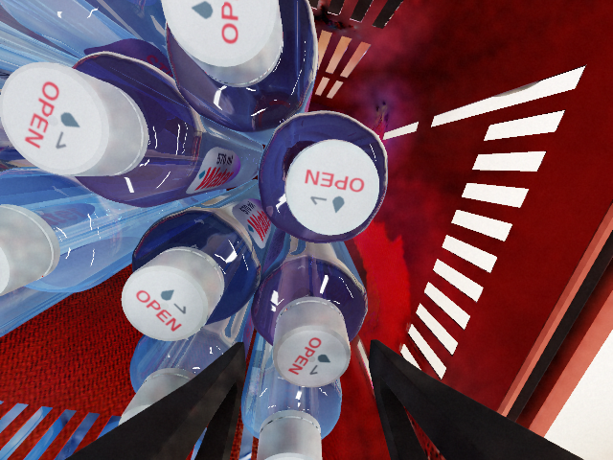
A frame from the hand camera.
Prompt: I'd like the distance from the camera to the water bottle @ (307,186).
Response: That's 0.082 metres.

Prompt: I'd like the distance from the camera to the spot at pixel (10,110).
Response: That's 0.072 metres.

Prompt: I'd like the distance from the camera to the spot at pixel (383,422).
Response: That's 0.091 metres.

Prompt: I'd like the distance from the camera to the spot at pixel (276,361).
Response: That's 0.100 metres.

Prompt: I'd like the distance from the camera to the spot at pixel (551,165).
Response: That's 0.090 metres.

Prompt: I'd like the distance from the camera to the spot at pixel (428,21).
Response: That's 0.135 metres.

